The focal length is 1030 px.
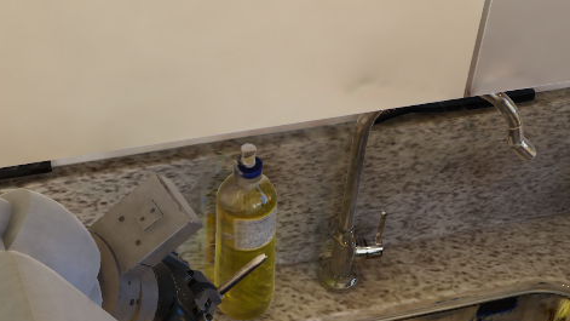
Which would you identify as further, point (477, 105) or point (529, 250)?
point (529, 250)

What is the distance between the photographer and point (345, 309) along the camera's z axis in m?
1.131

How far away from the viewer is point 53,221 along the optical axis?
559 millimetres

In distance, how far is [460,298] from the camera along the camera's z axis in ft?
3.777

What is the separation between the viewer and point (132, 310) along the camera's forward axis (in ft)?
2.084

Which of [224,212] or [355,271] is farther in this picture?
[355,271]

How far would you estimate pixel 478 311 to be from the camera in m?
1.176

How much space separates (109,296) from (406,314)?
0.584 m

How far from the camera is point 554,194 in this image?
1.213m

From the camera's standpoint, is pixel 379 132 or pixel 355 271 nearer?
pixel 379 132

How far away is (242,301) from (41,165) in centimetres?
25.6

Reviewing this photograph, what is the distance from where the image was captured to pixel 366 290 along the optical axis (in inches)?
45.32

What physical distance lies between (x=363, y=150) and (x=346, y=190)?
0.199 ft

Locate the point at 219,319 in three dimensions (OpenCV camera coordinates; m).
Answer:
(-0.071, 0.172, 1.114)

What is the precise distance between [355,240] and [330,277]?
61mm

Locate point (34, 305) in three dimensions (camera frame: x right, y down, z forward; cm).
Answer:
(-10.5, 6.1, 42.8)

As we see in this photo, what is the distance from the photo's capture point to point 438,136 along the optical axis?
3.564 feet
